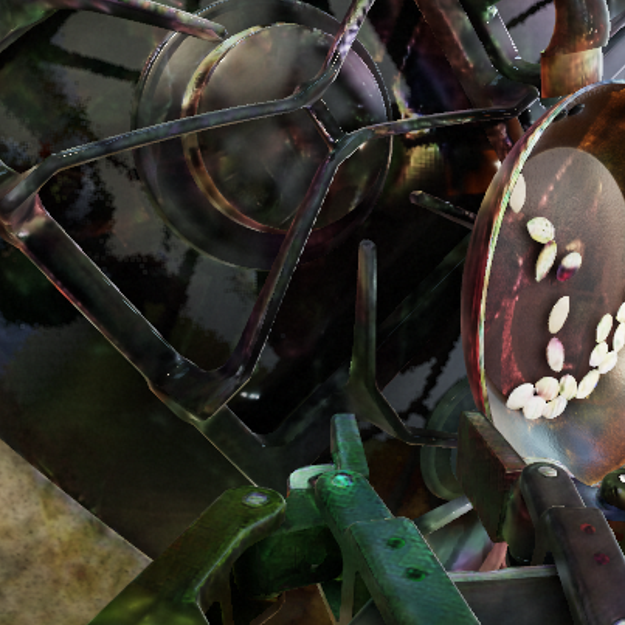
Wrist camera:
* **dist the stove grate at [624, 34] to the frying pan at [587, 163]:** 5.2 inches
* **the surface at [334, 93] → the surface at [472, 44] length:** 3.4 inches
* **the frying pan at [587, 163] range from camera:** 11.3 inches
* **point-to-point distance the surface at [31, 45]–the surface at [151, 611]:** 8.4 inches
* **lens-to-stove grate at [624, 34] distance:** 13.2 inches
